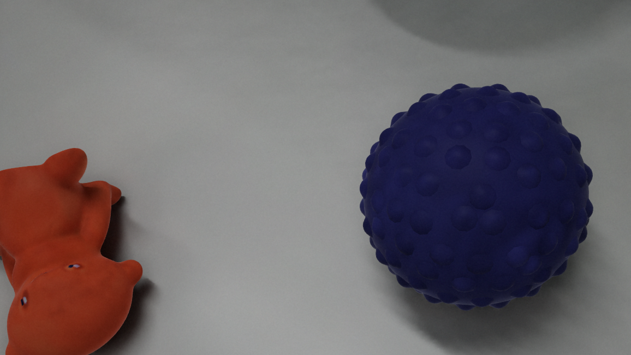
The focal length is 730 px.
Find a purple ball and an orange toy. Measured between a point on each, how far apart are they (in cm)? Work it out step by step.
Purple ball: at (460, 198), depth ≈ 23.7 cm
Orange toy: at (49, 266), depth ≈ 29.5 cm
Difference across the image ≈ 16.0 cm
Depth difference = 29.5 - 23.7 = 5.8 cm
Straight-line distance = sqrt(difference across the image^2 + depth difference^2) = sqrt(16.0^2 + 5.8^2) = 17.0 cm
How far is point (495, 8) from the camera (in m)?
0.368
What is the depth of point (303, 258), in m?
0.322
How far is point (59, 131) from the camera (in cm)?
36.7
